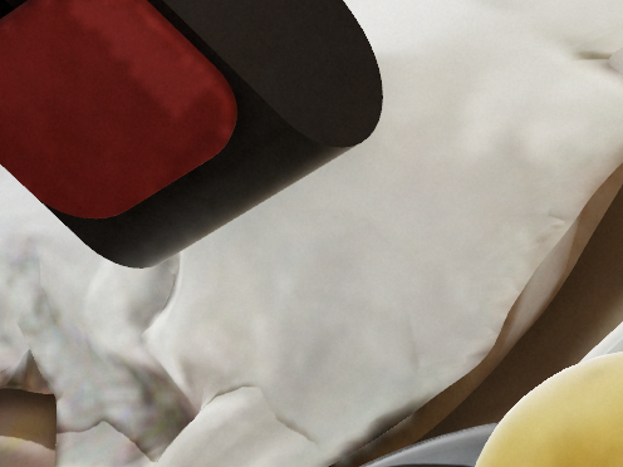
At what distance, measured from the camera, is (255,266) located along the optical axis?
0.542 meters

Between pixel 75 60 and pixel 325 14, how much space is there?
35mm

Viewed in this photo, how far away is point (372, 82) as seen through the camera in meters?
0.517

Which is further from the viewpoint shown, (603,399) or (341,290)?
(341,290)

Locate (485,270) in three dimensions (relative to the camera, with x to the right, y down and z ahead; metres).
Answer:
(0.023, 0.005, 0.539)

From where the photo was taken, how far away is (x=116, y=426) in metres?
0.573

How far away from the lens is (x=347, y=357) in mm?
538

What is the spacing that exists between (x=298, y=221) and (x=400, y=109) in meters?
0.022

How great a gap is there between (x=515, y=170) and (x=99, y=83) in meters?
0.070

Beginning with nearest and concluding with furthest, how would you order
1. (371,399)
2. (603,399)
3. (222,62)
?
(603,399) → (222,62) → (371,399)

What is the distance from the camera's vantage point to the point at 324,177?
1.786 feet

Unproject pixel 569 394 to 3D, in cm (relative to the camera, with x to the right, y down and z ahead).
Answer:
(2.8, 1.7, 44.2)

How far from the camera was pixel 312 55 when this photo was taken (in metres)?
0.511

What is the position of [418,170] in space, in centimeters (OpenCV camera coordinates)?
(1.4, -0.8, 54.6)

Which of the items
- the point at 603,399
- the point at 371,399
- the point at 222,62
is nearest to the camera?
the point at 603,399

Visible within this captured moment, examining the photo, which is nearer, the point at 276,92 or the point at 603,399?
the point at 603,399

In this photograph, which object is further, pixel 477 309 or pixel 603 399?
pixel 477 309

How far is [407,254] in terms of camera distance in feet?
1.773

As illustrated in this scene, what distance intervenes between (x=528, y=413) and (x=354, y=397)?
0.093 m

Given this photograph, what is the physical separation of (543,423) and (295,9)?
0.294ft

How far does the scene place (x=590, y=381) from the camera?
0.443 meters

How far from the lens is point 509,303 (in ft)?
1.761
